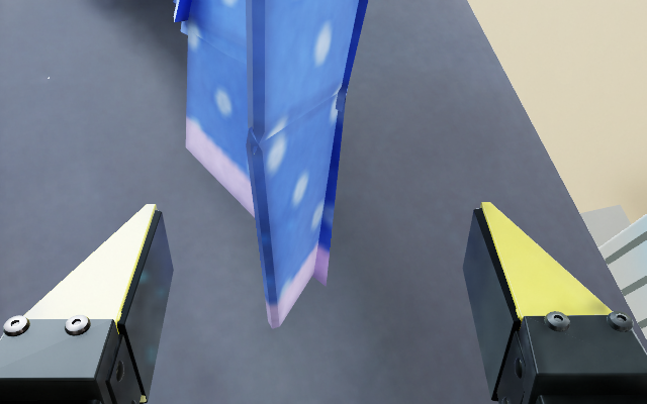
In this image, the depth of the surface at column 547, row 290 is roughly eleven centimetres.
In this image, the depth of the surface at column 302, row 309 is roughly thirty centimetres.
How much farther the surface at column 475, row 105 is than the surface at column 201, row 349 from the camera: ten centimetres.
The surface at column 155, row 77 lies at roughly thirty-five centimetres from the camera.
